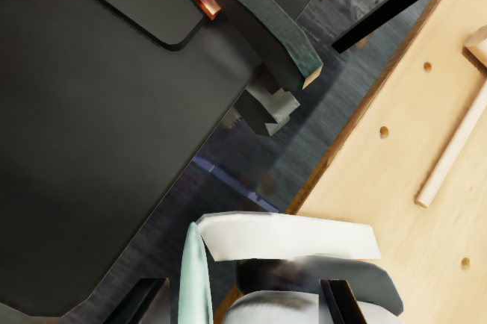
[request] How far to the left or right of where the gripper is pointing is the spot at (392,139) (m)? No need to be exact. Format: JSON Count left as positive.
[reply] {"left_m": -0.11}
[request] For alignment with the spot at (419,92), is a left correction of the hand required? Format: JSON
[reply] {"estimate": false}
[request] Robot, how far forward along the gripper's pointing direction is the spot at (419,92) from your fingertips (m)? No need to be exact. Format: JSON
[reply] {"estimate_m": 0.21}
